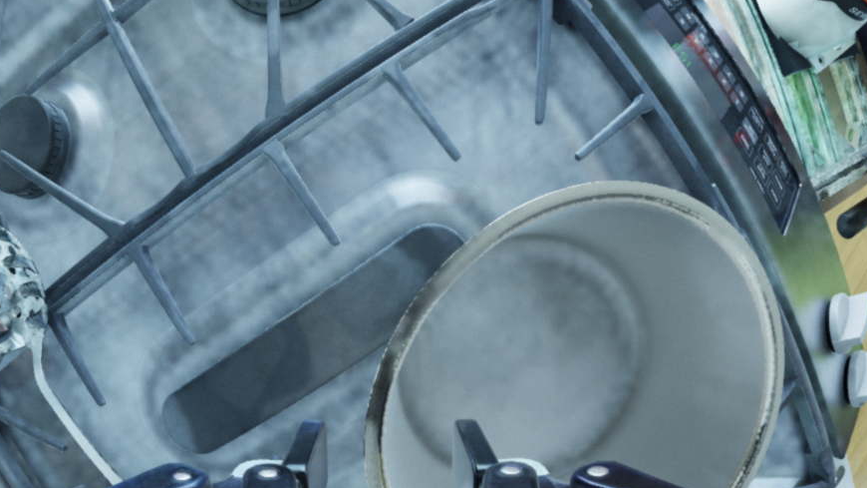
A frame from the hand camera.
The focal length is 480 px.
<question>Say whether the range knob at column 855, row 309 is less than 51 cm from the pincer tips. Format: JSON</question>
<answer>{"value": true}</answer>
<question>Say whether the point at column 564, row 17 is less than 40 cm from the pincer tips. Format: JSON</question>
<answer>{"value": true}</answer>
